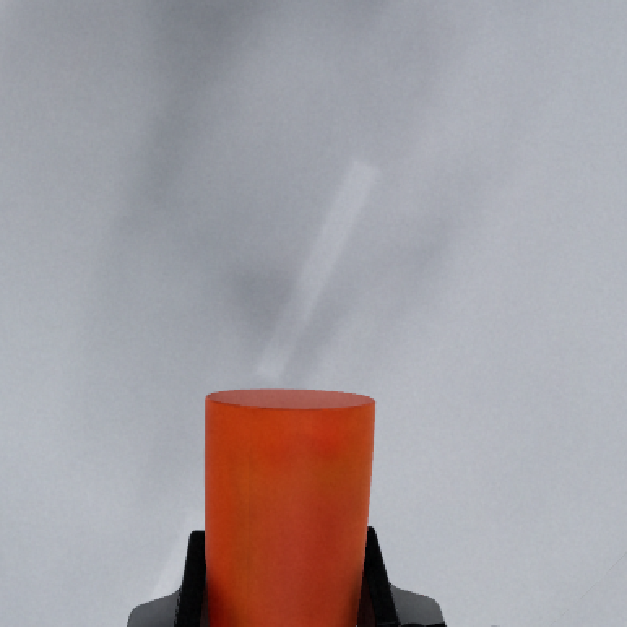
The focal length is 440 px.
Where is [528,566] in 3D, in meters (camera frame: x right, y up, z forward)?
(0.186, -0.204, 0.299)

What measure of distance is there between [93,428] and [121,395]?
3.3 cm

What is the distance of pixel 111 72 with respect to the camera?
0.558ft

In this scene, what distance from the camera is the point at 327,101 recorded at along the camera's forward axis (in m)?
0.183

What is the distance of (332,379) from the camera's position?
0.228 m

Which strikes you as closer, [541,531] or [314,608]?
[314,608]

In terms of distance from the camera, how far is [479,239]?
20.8cm

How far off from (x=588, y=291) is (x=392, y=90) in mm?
153

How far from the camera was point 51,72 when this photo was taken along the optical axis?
0.166 meters

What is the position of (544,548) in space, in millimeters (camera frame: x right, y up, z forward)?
(194, -185, 292)

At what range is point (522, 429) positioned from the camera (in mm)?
248

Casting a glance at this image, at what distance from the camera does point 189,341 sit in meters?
0.217

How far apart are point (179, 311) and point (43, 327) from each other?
81 millimetres

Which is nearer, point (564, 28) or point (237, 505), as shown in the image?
point (237, 505)

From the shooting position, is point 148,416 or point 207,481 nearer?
point 207,481

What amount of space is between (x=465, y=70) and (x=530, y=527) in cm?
30.3

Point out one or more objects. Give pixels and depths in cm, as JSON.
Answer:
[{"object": "orange cylinder", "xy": [265, 570], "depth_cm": 9.1}]

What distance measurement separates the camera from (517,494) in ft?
0.876
